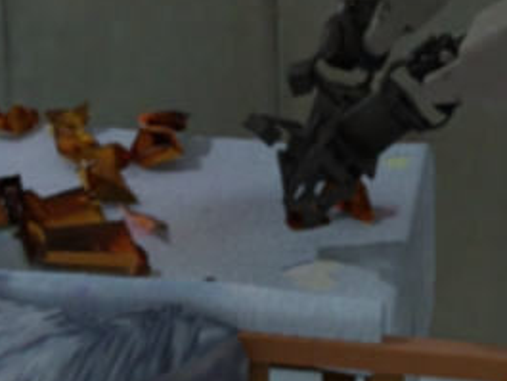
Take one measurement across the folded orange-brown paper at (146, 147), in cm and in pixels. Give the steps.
Real span ≈ 6.1 cm
Edge pixels: (130, 154), (175, 136)
Span in pixels = √((175 − 130)² + (154 − 136)²) = 48 px
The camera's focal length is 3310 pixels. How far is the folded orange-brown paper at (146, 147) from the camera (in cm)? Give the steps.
Depth = focal length × real span / span in pixels = 3310 × 6.1 / 48 = 420.6 cm
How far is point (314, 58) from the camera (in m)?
3.80
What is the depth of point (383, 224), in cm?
394.8
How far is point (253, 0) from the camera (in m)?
4.59
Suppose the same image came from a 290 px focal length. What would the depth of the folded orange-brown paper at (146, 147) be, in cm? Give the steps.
Depth = focal length × real span / span in pixels = 290 × 6.1 / 48 = 36.9 cm
